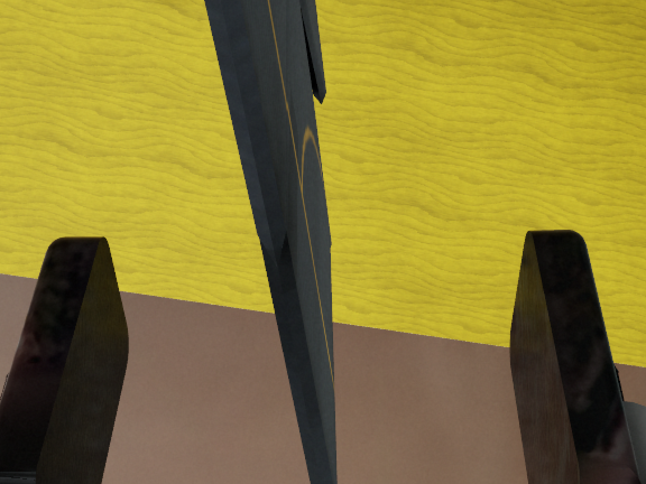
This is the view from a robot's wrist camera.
(1) Camera distance of the dark trousers seen at 289,173? A rough figure will do.
Solution: Approximately 16 centimeters.
(2) Based on this photo, what's the distance between the spot at 122,39 and the dark trousers seen at 289,173? A rough figure will do.
Solution: Approximately 40 centimeters.
(3) Work out how far the spot at 589,405 is from the camera's viewpoint. A rough figure will do.
Solution: Approximately 10 centimeters.
(4) Looking at this photo, what's the depth of the spot at 561,461? A rough figure will do.
Solution: Approximately 10 centimeters.
(5) Please tell me the depth of the spot at 214,150 as seen from the camera. A rough figure will do.
Solution: Approximately 55 centimeters.
